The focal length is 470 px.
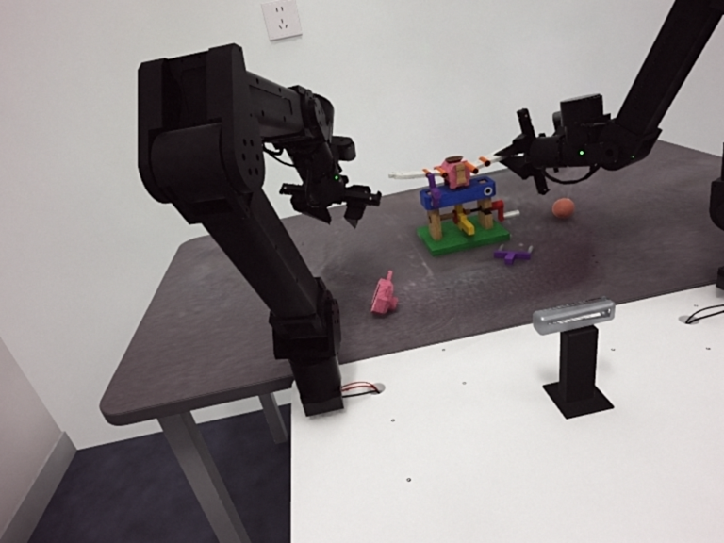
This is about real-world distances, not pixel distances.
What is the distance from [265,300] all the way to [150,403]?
0.33 metres

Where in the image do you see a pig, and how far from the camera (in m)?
(454,166), 0.934 m

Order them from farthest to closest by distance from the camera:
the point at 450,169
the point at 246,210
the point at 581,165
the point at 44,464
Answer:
the point at 44,464 → the point at 450,169 → the point at 581,165 → the point at 246,210

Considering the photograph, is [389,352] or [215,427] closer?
[389,352]

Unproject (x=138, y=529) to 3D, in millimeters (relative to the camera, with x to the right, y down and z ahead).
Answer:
(-669, 771, 1412)

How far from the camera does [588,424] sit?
0.54 meters

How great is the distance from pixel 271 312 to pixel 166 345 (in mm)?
382

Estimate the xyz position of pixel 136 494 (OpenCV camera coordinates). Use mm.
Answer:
(-731, 722, 1529)

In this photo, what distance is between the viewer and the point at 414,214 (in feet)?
3.94

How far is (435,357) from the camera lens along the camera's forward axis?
0.69 meters

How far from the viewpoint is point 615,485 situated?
18.47 inches

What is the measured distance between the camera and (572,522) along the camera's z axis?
0.44 meters

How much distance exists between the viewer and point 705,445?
49.1 cm

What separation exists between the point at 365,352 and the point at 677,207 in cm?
73.7

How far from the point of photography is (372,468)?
0.54 meters

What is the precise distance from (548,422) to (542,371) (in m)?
0.09

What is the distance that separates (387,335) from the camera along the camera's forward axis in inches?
29.99

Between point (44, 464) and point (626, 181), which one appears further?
point (44, 464)

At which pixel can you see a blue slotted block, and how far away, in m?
(468, 193), 0.961 m
